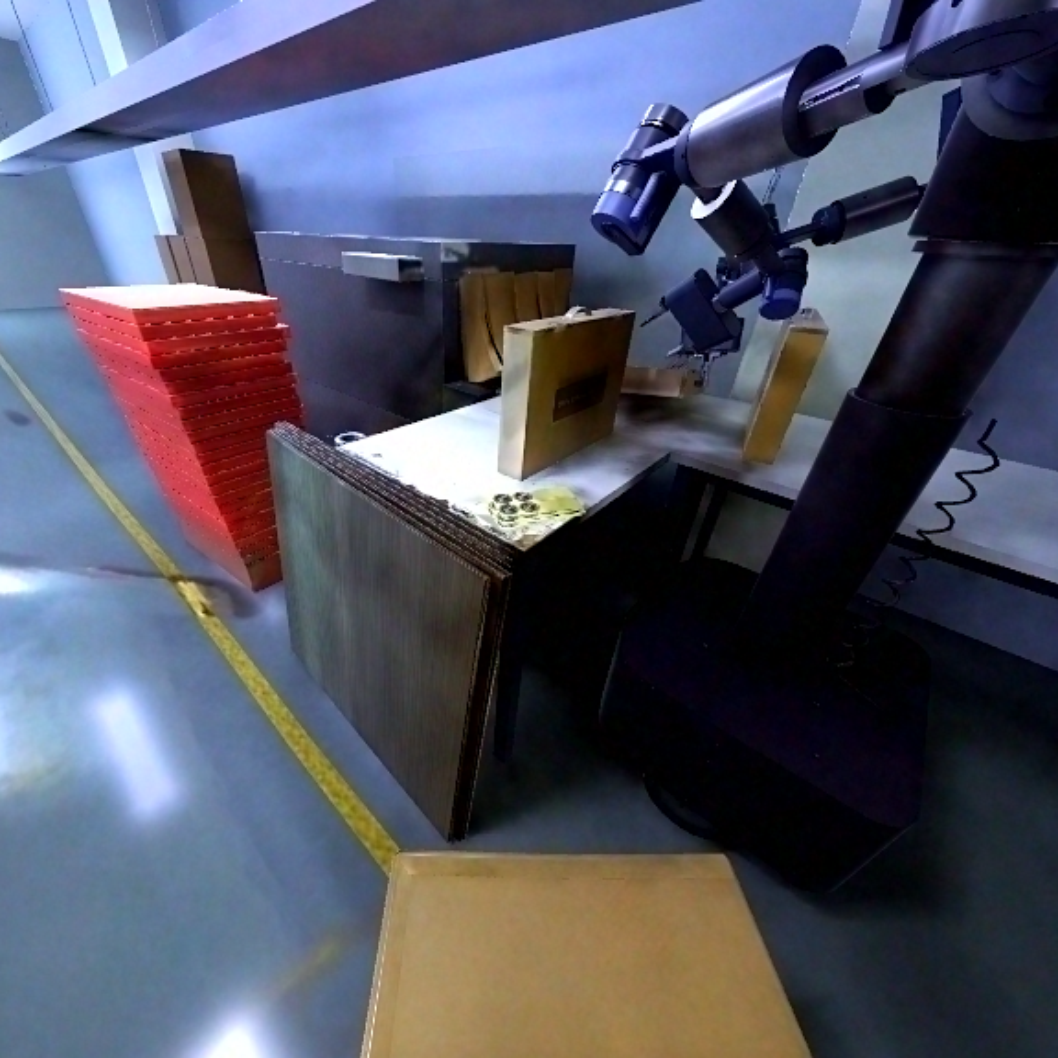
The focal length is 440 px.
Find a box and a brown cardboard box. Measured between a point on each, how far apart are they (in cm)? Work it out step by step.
Box: at (796, 348), depth ~ 96.3 cm
Brown cardboard box: at (564, 414), depth ~ 100.2 cm
Offset across the image ~ 51.3 cm
Depth offset = 100.2 - 96.3 = 3.9 cm
Straight-line distance = sqrt(offset across the image**2 + depth offset**2) = sqrt(51.3**2 + 3.9**2) = 51.4 cm
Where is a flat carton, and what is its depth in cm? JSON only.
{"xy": [423, 638], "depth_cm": 85.9}
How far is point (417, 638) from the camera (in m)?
0.874
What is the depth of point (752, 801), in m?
0.876
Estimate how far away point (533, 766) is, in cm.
119.2
